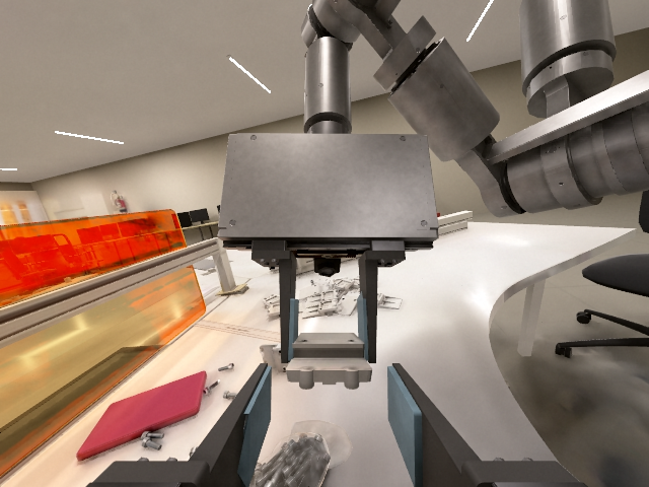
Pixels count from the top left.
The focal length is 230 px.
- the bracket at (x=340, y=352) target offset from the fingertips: 7 mm to the right, 12 mm up, 22 mm forward
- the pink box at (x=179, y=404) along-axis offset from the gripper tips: 212 mm
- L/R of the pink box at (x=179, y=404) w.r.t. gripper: left
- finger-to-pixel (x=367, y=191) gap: 128 mm
